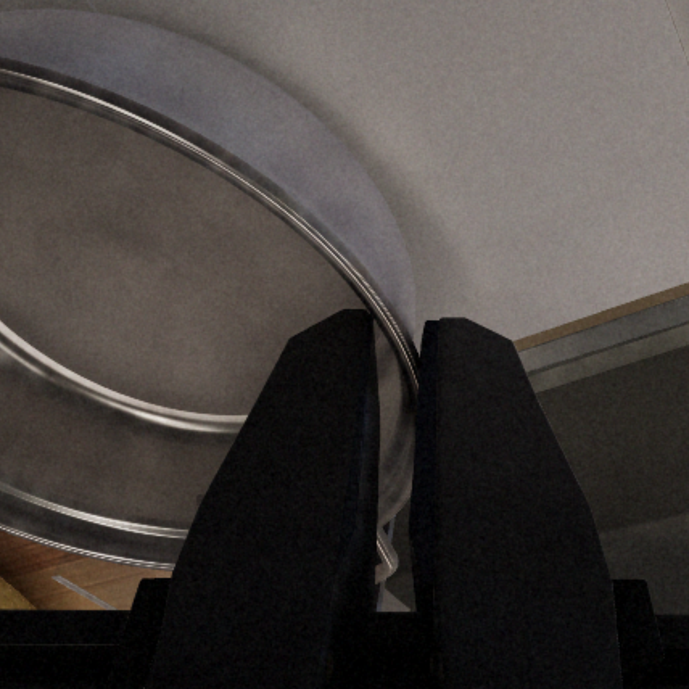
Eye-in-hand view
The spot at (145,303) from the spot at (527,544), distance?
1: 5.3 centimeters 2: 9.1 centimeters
2
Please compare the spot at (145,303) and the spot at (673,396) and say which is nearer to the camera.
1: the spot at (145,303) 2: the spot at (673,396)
1
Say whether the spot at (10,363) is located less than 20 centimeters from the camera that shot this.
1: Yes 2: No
1
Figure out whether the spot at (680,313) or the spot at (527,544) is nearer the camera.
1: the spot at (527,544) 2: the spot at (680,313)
1
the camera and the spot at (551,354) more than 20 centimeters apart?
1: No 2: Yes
2
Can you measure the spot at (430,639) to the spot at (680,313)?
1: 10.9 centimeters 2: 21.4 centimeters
2
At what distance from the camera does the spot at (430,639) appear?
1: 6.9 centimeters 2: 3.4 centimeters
1
